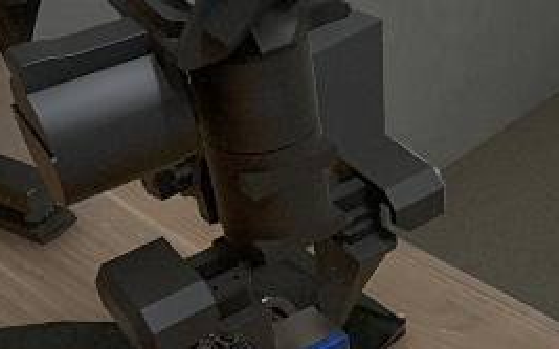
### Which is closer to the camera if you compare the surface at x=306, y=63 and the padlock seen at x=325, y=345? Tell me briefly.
That would be the surface at x=306, y=63.

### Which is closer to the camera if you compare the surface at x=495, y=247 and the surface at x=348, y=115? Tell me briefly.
That would be the surface at x=348, y=115.

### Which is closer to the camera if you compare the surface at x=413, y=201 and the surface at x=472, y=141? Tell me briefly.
That would be the surface at x=413, y=201.

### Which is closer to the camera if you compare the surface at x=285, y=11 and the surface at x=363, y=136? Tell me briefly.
That would be the surface at x=285, y=11.

